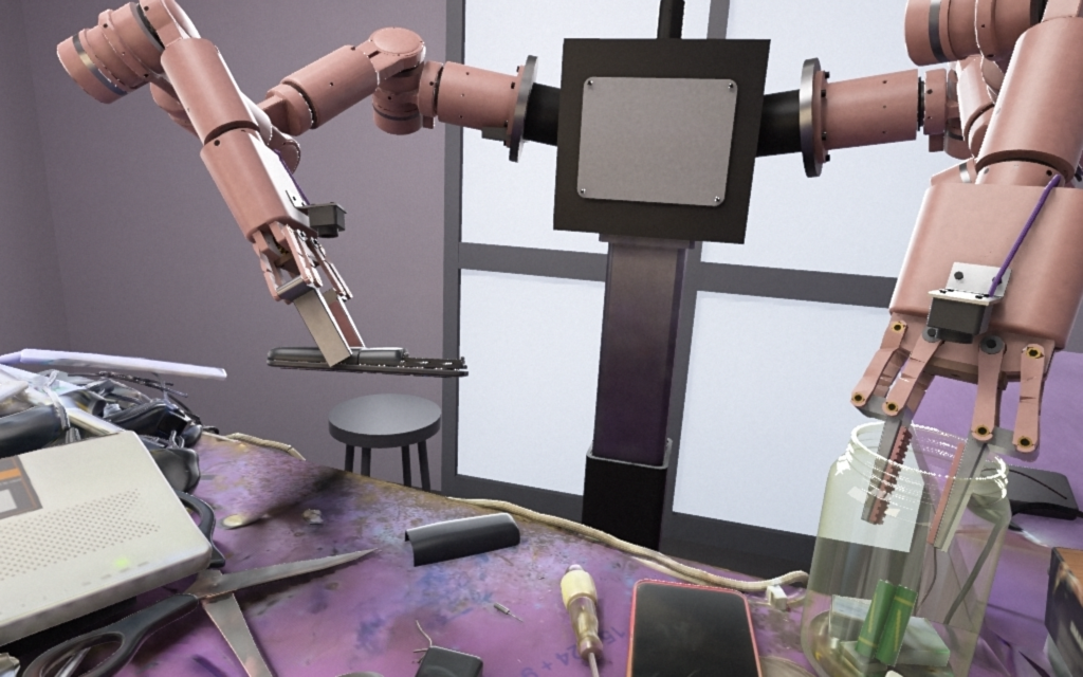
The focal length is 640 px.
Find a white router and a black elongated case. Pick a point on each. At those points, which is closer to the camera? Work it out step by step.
White router: pixel (69, 506), depth ≈ 41.8 cm
Black elongated case: pixel (439, 537), depth ≈ 49.2 cm
Comparison: 41.8 < 49.2
Closer to the camera: white router
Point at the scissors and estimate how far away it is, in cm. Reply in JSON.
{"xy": [224, 602], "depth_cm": 42.0}
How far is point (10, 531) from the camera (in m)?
0.389
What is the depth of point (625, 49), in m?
0.924
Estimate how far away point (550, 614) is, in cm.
43.8
